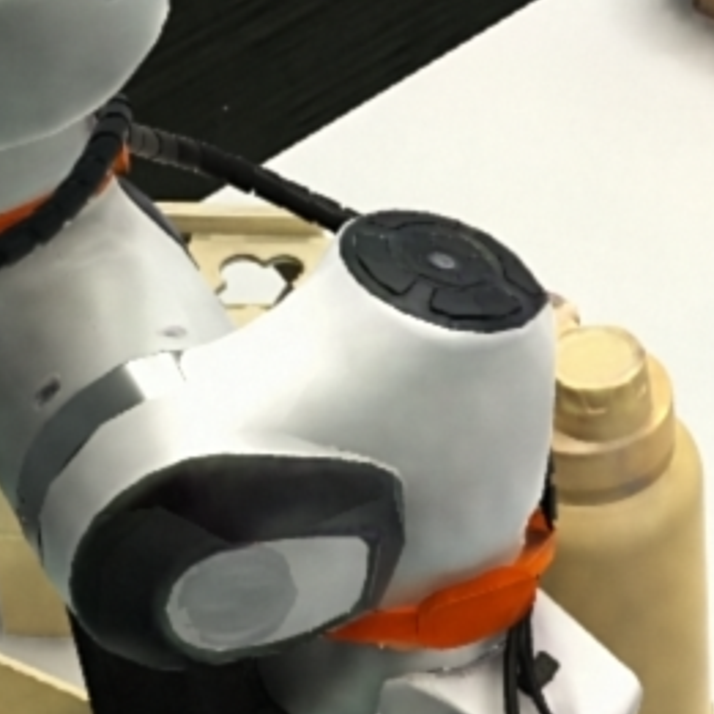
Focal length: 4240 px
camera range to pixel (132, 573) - 1.32 metres
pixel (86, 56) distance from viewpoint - 1.18 metres
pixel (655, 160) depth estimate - 2.14 metres
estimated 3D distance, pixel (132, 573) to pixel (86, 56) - 0.21 metres
